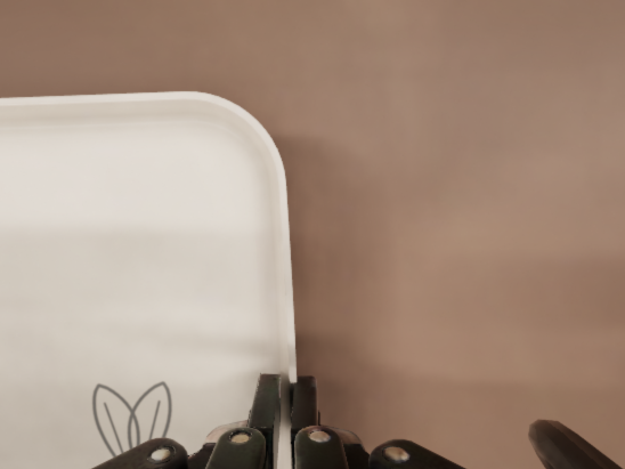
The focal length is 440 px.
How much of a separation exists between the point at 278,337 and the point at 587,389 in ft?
0.455

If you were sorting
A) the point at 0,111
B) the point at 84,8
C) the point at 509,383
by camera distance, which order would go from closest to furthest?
the point at 0,111 → the point at 84,8 → the point at 509,383

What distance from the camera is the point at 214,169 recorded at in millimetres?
152

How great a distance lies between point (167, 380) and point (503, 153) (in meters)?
0.159

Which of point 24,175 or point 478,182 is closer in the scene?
point 24,175

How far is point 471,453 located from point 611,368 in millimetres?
70

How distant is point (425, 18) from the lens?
0.176 metres

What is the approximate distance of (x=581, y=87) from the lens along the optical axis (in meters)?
0.181

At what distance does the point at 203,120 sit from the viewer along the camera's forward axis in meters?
0.149

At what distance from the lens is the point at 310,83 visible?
0.178 metres

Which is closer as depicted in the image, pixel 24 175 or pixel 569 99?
pixel 24 175

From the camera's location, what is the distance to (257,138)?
143mm

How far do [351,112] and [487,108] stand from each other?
55 mm

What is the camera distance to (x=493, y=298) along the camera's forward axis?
191mm

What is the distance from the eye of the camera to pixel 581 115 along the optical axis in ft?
0.597

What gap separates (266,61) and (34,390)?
0.153 meters

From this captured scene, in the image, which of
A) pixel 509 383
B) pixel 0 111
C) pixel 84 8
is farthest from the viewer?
pixel 509 383

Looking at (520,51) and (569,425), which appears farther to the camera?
(569,425)

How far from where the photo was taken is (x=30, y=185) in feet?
0.487

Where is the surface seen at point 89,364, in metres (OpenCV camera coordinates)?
(-0.081, 0.047, 0.156)

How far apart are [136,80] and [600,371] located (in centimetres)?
23.1

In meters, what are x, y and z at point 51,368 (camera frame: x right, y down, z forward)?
(-0.095, 0.048, 0.155)

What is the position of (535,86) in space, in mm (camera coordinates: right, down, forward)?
(90, -61, 180)
